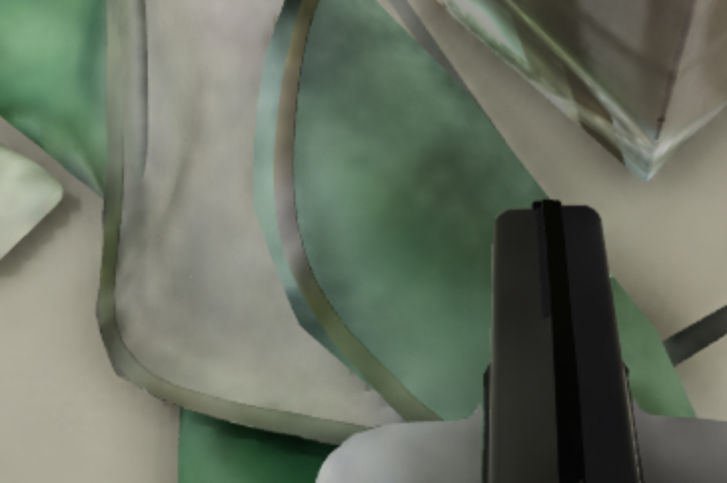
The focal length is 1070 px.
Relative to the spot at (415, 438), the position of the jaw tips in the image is higher.
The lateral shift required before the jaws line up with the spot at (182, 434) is 51 millimetres to the left.
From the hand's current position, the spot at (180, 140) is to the left.
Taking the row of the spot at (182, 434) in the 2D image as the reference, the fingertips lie above it.
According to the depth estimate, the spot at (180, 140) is 166 millimetres from the camera.
